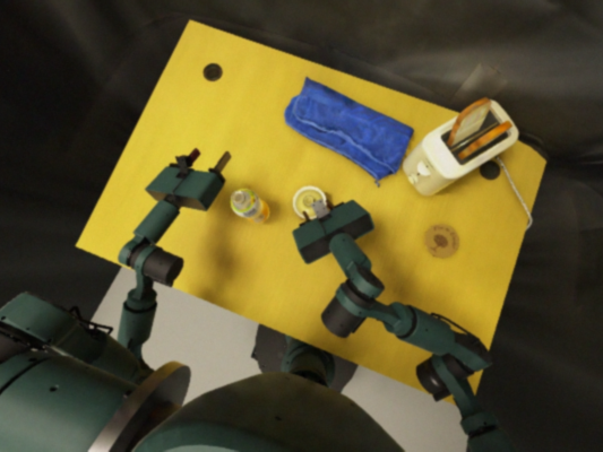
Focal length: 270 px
- line length the blue towel near (378, 132) to the brown coaster near (448, 244): 15 inches.
- the brown coaster near (448, 244) vs point (277, 68) nearer: The brown coaster near (448, 244).
- point (206, 338) depth estimate: 59 inches.
- 3D dist point (479, 284) to point (330, 136): 23 inches.
- camera-to-brown bread slice near (462, 131) distance: 24 inches.
- camera-nearest of the blue towel near (378, 132) and point (194, 297): The blue towel near (378, 132).
